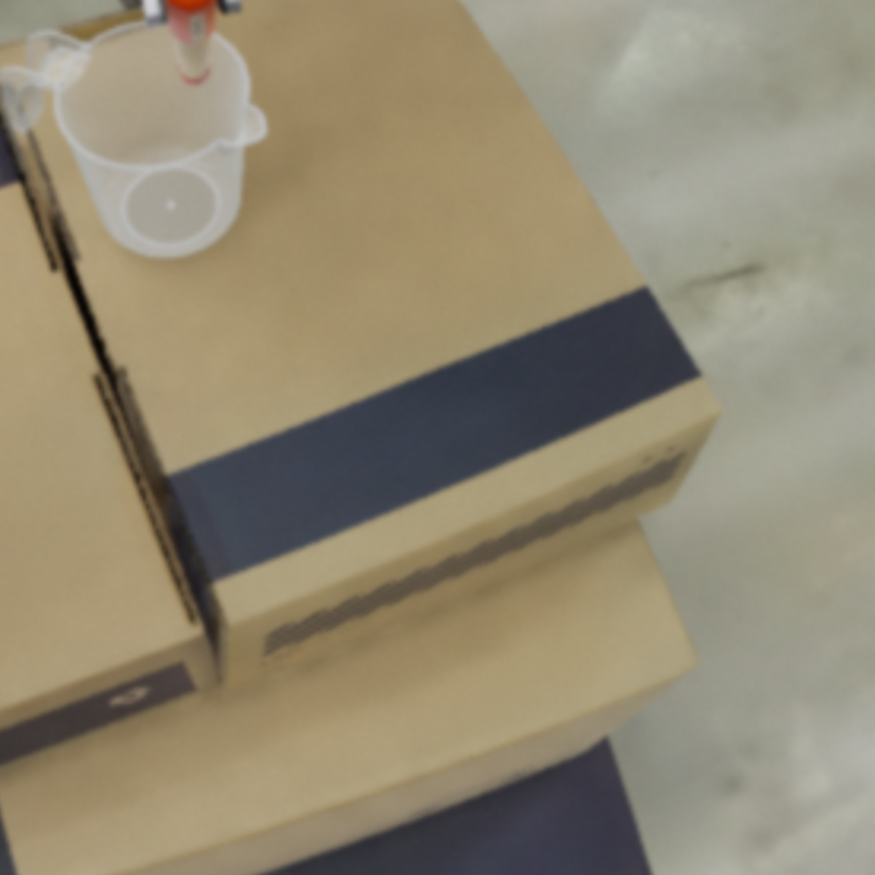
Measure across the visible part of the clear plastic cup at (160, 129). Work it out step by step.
Real size ≈ 10.5 cm
Endpoints: (80, 41), (237, 213)
Apparent size = √((237 - 80)² + (213 - 41)²) = 233 px
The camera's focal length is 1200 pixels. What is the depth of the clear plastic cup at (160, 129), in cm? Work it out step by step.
Depth = focal length × real size / apparent size = 1200 × 10.5 / 233 = 54.1 cm
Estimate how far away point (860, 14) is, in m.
1.61
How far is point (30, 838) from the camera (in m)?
0.54
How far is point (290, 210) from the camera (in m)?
0.57
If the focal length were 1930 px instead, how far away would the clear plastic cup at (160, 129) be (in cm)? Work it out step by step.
Depth = focal length × real size / apparent size = 1930 × 10.5 / 233 = 87.0 cm
